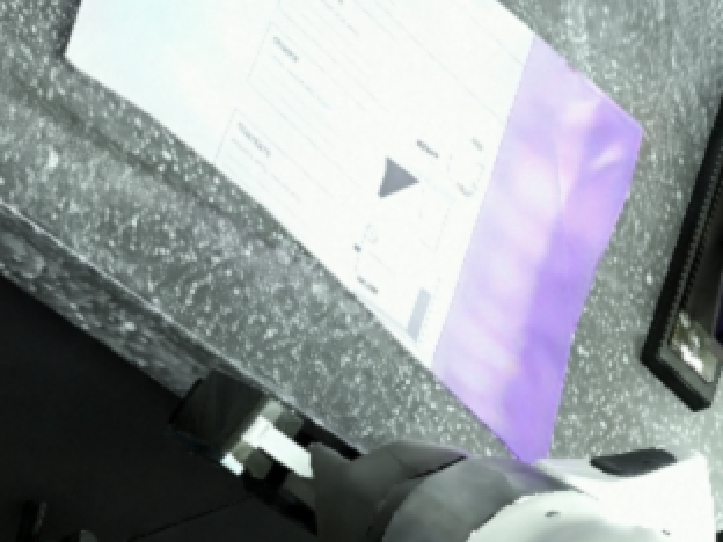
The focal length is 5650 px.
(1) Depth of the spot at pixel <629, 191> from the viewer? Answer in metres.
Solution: About 2.32 m from the camera.
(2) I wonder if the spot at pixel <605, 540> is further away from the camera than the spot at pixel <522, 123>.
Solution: Nope.
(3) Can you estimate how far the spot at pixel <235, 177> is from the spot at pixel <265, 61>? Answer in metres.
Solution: Around 0.06 m.
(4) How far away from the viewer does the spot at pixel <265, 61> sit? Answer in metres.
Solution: That's 2.18 m.
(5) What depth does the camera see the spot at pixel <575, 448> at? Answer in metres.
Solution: 2.25 m.
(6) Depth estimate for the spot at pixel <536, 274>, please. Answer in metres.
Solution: I'd estimate 2.26 m.
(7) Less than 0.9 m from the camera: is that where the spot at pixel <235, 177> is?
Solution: Nope.
